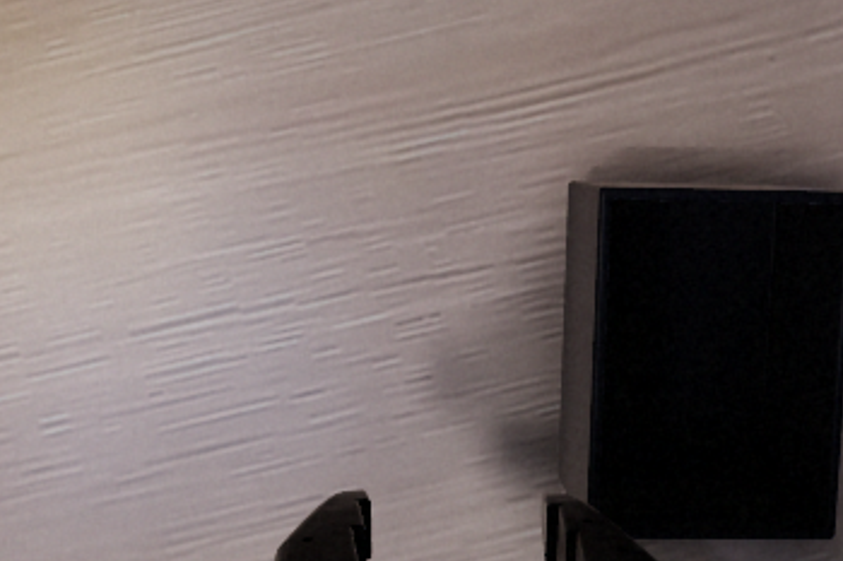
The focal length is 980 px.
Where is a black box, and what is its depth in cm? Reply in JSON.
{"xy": [687, 384], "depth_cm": 22.7}
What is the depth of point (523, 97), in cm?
22.0
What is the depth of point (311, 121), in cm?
21.9
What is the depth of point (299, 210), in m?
0.221
